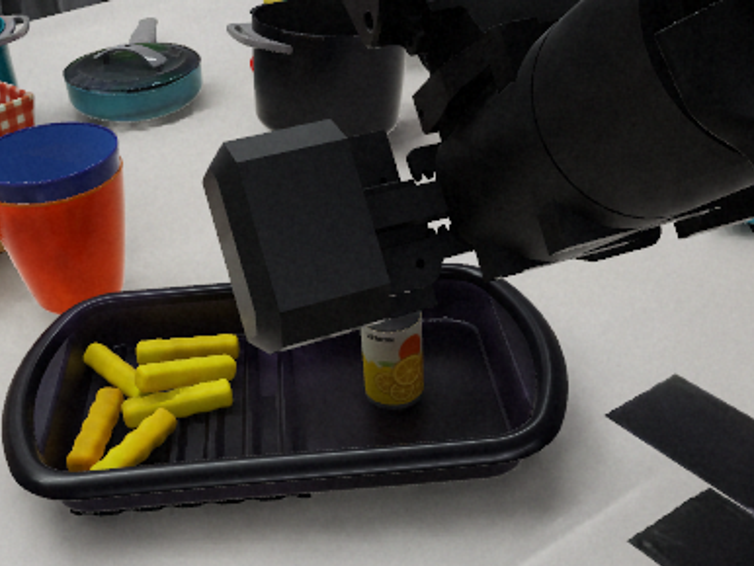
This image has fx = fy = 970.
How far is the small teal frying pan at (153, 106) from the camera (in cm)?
77.6
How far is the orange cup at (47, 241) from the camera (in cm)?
51.3
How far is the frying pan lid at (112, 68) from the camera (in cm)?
82.1
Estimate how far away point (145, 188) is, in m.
0.679
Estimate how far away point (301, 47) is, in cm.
65.0
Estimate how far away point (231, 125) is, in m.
0.759
